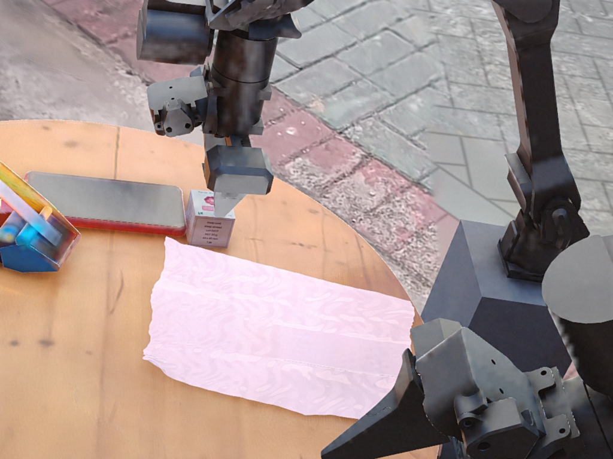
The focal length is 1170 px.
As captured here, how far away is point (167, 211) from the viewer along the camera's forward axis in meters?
1.25

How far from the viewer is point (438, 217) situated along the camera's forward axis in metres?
2.31

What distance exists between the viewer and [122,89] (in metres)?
2.43

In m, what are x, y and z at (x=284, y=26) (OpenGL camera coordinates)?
(-0.020, 0.189, -1.088)

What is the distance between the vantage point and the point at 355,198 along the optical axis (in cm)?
231.5

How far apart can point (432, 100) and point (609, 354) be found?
2.10 meters

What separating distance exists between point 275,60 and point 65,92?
0.49m

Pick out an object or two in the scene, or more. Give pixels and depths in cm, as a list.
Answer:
- pale pink sheet [292,328]: 117.0 cm
- red cased phone [64,193]: 123.0 cm

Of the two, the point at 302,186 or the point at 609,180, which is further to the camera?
the point at 609,180

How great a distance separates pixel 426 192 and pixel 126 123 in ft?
2.04

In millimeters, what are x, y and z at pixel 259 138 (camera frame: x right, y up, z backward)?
(-97, 186, -2399)

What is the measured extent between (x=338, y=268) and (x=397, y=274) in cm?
91.7

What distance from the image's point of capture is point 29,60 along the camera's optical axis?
243.7 cm

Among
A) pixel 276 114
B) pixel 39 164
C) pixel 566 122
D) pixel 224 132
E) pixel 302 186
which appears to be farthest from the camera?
pixel 566 122

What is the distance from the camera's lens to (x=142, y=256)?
1.20m

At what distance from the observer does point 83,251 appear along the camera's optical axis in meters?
1.19

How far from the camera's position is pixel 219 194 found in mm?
1159

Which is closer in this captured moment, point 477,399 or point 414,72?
point 477,399
